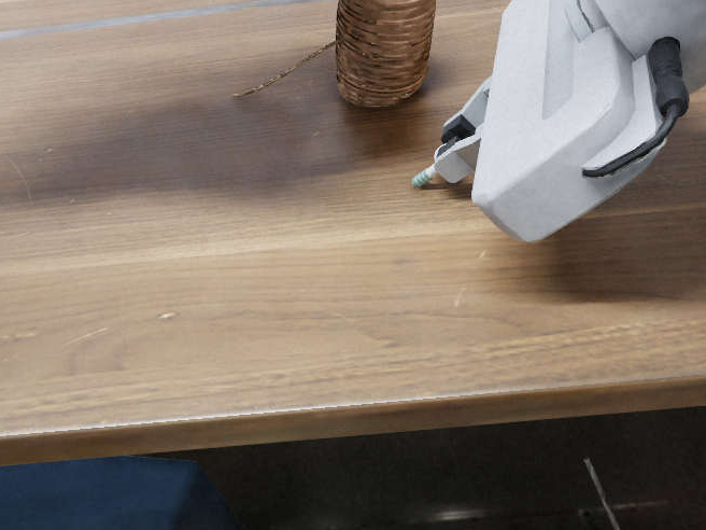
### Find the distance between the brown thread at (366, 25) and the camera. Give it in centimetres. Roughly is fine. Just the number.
42

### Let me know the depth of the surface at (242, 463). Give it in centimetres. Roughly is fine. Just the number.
125

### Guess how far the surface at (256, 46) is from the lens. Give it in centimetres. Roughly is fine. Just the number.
56

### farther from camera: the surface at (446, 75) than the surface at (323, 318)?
yes

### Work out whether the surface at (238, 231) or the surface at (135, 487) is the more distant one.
surface at (135, 487)

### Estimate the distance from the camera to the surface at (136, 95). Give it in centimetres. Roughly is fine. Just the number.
52

